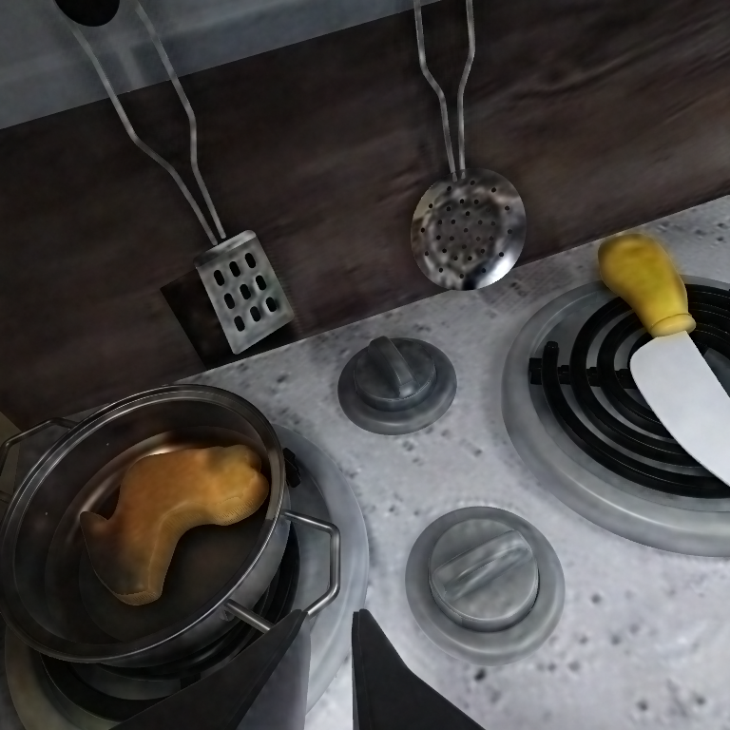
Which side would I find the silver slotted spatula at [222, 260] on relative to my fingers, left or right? left
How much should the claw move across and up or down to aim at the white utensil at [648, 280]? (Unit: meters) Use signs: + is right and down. [0.122, -0.007]
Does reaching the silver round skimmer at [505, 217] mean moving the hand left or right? right
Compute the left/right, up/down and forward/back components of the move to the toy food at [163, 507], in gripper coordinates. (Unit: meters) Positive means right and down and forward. [-0.063, 0.045, 0.079]
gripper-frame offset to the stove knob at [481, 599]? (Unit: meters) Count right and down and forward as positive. [0.044, 0.063, 0.055]
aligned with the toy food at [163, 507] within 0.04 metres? No
